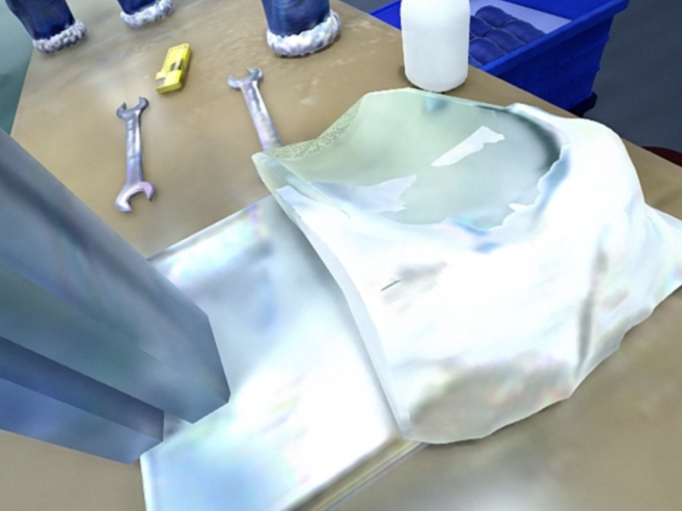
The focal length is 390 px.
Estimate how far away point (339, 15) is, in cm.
41.7
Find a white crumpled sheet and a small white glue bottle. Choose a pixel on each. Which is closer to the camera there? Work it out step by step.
White crumpled sheet: at (447, 327), depth ≈ 10.9 cm
Small white glue bottle: at (427, 25), depth ≈ 24.6 cm
Compare the depths: 10.9 < 24.6
Closer to the camera: white crumpled sheet
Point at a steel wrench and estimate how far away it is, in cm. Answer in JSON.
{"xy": [133, 185], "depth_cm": 27.9}
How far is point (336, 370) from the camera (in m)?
0.151
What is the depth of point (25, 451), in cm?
16.9
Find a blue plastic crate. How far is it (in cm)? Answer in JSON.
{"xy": [566, 61], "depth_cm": 93.9}
